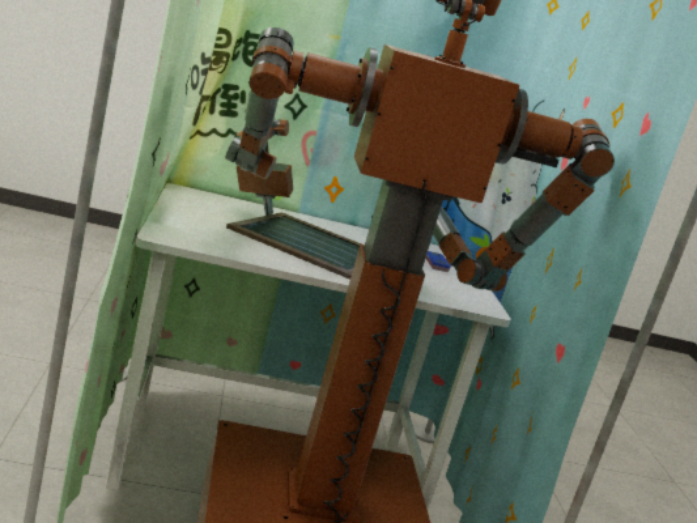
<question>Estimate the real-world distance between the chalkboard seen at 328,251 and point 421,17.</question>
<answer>2.6 feet</answer>
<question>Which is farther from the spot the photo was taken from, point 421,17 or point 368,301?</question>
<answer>Point 421,17</answer>
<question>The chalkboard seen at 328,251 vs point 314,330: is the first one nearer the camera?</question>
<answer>Yes</answer>
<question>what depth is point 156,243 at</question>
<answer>6.7 feet</answer>
